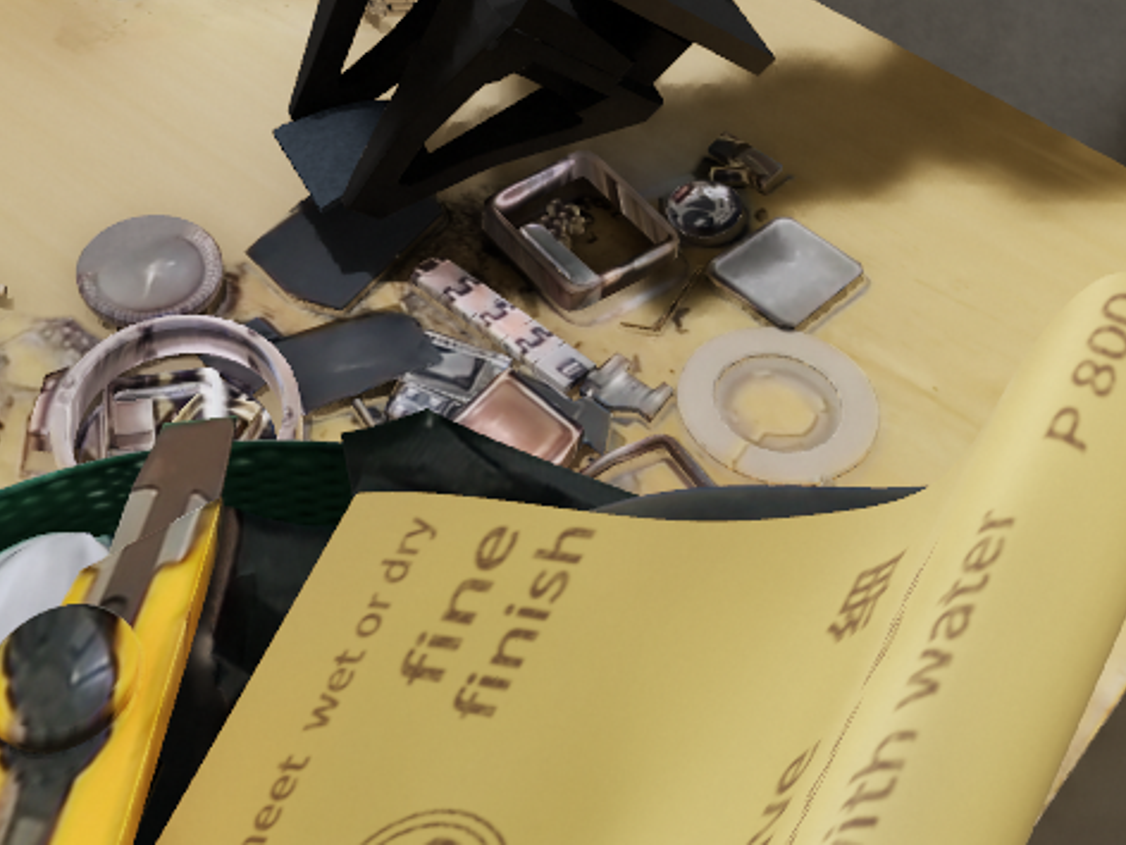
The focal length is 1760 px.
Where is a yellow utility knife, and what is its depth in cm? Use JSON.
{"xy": [53, 700], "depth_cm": 30.2}
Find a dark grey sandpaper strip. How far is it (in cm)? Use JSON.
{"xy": [337, 354], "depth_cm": 45.6}
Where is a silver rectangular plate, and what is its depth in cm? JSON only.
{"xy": [781, 290], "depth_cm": 46.7}
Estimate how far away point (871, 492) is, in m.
0.303
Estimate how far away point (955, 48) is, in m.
0.678
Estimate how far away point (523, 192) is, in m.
0.489
